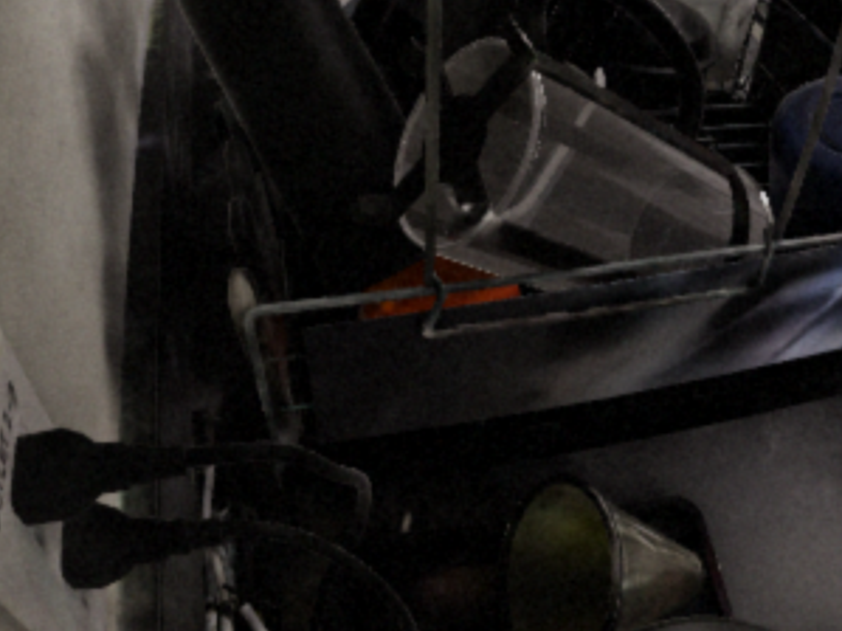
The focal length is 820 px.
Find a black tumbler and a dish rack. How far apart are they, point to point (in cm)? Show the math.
Black tumbler: at (313, 136), depth ≈ 38.1 cm
Dish rack: at (587, 350), depth ≈ 36.7 cm
Offset across the image ≈ 16.2 cm
Depth offset = 38.1 - 36.7 = 1.4 cm
Total distance = sqrt(offset across the image^2 + depth offset^2) = sqrt(16.2^2 + 1.4^2) = 16.3 cm
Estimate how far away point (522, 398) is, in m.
0.39
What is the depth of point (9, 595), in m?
0.19
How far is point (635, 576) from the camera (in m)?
0.32
